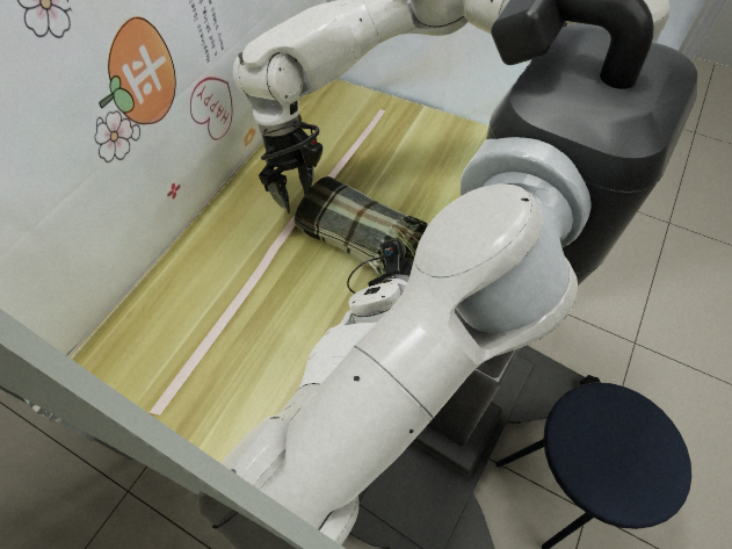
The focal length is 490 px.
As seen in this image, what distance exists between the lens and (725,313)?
175.9 cm

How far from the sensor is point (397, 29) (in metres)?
0.801

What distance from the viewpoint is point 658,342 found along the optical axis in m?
1.702

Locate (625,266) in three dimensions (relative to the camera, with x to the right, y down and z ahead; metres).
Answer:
(0.985, -0.030, 1.874)

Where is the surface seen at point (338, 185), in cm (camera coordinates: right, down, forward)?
(-5.9, -18.7, 103.9)

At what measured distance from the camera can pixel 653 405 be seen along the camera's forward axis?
1.130 m

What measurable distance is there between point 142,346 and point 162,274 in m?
0.157

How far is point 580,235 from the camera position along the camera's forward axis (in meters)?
0.508

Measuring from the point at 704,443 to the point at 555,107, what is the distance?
1.526 m

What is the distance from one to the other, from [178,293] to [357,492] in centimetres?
68.9

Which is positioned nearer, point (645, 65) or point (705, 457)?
point (645, 65)

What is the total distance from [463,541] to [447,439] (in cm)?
26.5

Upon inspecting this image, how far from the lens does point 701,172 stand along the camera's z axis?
2.131 meters

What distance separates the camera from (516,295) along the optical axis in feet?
1.362

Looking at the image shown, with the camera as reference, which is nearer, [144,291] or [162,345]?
[162,345]

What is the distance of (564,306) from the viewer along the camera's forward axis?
1.428ft

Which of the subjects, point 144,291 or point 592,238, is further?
point 144,291
